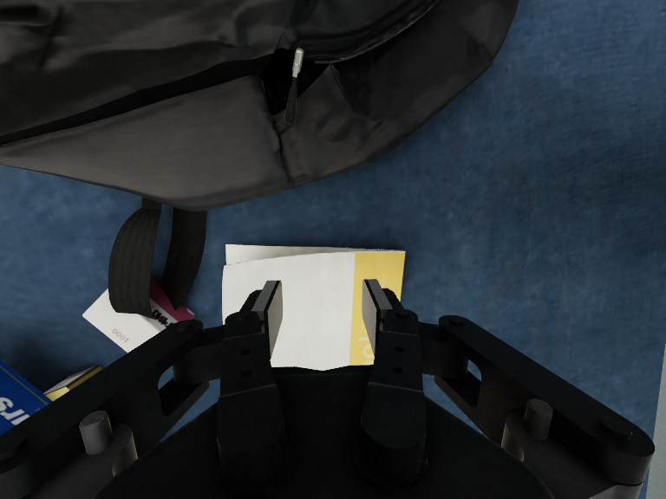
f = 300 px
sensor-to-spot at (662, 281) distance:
11.0 in
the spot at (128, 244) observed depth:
8.0 in
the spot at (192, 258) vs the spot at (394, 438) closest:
The spot at (394, 438)
